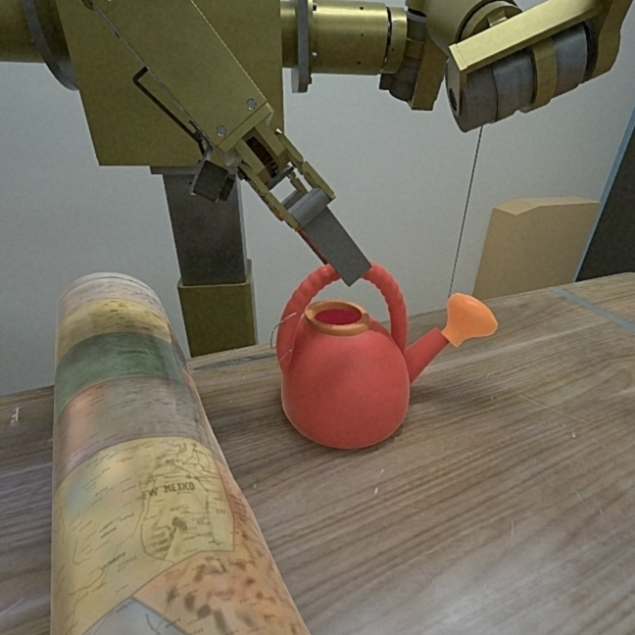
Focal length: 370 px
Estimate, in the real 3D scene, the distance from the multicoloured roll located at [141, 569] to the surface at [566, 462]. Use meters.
Around 0.323 meters.

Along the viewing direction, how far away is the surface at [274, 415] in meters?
Around 0.358 meters.

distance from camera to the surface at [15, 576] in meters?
Around 0.242 meters.

